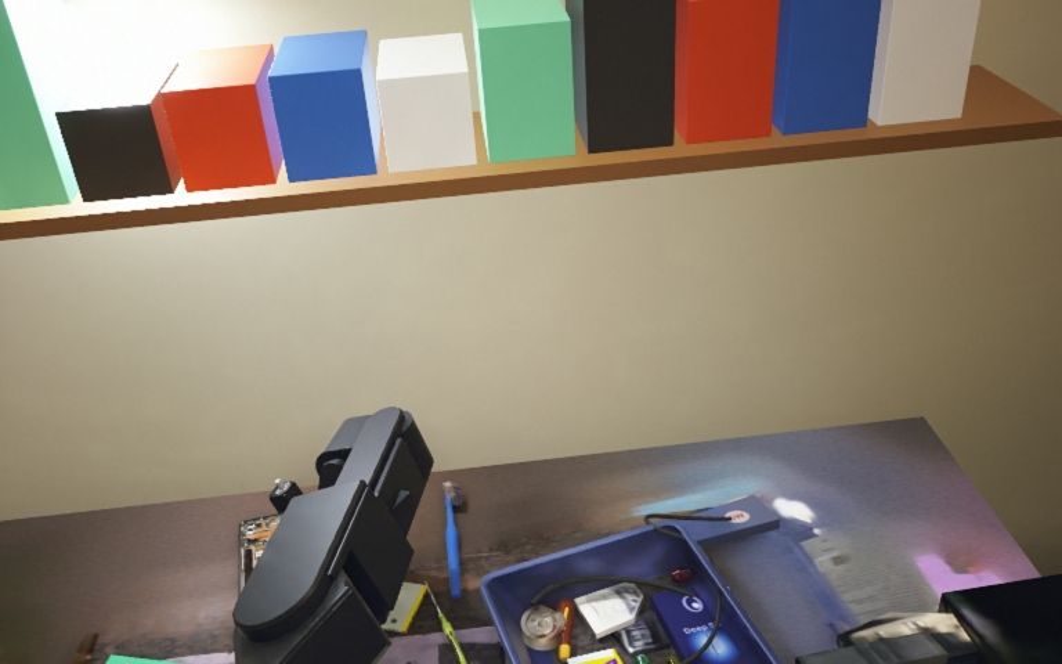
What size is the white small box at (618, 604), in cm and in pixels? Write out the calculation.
Actual span ≈ 7.5 cm
Edge pixels: (584, 619), (642, 595)
Span in pixels = √((642 - 584)² + (619 - 595)²) = 63 px
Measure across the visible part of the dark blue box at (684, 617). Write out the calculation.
Actual span ≈ 5.7 cm
Edge pixels: (663, 629), (707, 606)
Span in pixels = √((707 - 663)² + (629 - 606)²) = 50 px
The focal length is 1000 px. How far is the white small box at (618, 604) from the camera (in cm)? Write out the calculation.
Depth = focal length · actual span / span in pixels = 1000 · 7.5 / 63 = 119.0 cm
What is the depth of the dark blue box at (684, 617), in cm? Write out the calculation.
Depth = focal length · actual span / span in pixels = 1000 · 5.7 / 50 = 114.0 cm
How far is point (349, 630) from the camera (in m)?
0.787
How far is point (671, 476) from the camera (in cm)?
134.2
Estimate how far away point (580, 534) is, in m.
1.258
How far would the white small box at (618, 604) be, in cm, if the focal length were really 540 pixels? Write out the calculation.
Depth = focal length · actual span / span in pixels = 540 · 7.5 / 63 = 64.3 cm
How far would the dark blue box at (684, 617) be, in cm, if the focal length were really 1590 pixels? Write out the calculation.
Depth = focal length · actual span / span in pixels = 1590 · 5.7 / 50 = 181.3 cm
